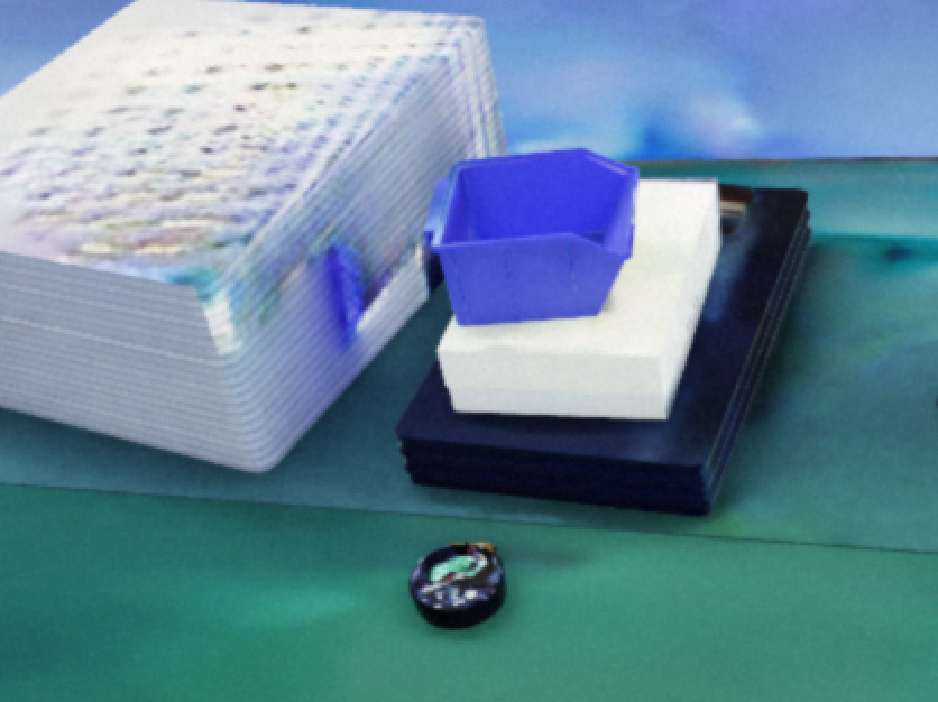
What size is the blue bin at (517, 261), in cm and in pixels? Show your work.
Real size ≈ 12.8 cm
Opposite edges: (426, 245), (634, 228)
Apparent size = √((634 − 426)² + (245 − 228)²) = 209 px
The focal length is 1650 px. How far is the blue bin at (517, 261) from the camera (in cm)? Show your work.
Depth = focal length × real size / apparent size = 1650 × 12.8 / 209 = 101.1 cm
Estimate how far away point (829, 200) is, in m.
1.234
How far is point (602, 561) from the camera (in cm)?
97.9
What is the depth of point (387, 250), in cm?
118.4
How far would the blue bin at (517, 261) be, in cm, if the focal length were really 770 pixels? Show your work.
Depth = focal length × real size / apparent size = 770 × 12.8 / 209 = 47.2 cm
